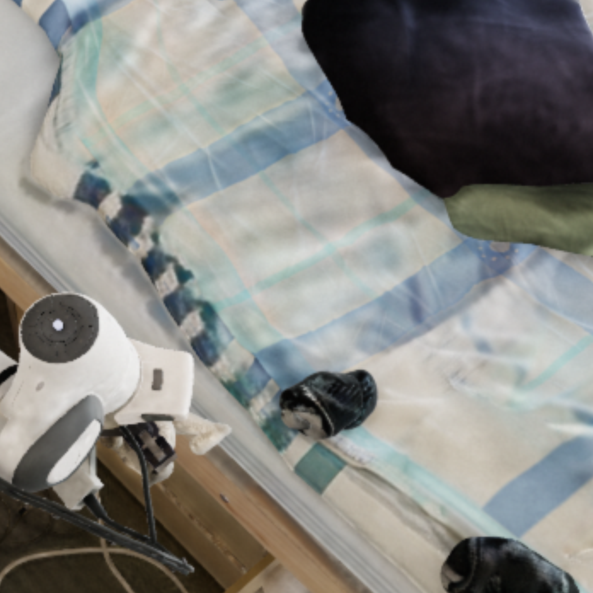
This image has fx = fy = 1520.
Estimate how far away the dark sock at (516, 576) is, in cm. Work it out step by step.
Real size ≈ 13.3 cm
Edge pixels: (446, 559), (579, 592)
Size in pixels = √((579 - 446)² + (592 - 559)²) = 137 px
Distance = focal length × real size / size in pixels = 1520 × 13.3 / 137 = 147.6 cm
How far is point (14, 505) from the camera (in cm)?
282.6
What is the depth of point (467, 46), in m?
1.82
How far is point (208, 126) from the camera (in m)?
1.88
